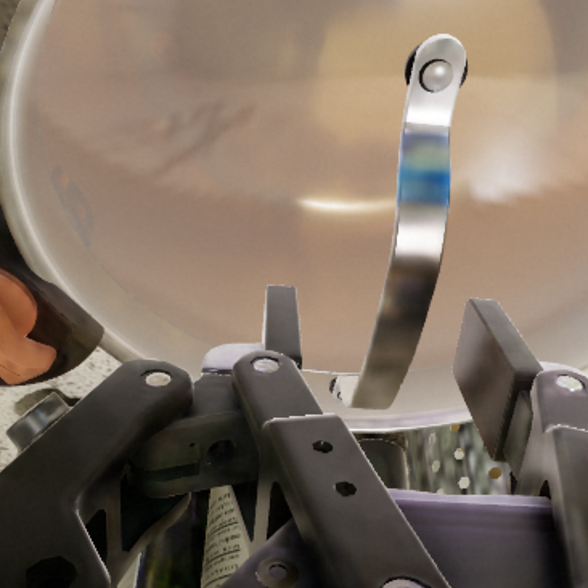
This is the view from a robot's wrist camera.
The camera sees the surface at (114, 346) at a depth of 0.259m.
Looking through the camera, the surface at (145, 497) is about 0.123m away.
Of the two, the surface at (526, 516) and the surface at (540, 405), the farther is the surface at (540, 405).
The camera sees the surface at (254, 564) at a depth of 0.085m.
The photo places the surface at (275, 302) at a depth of 0.155m.
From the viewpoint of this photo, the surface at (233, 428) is 0.120m away.
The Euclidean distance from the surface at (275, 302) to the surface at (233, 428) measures 0.041m.
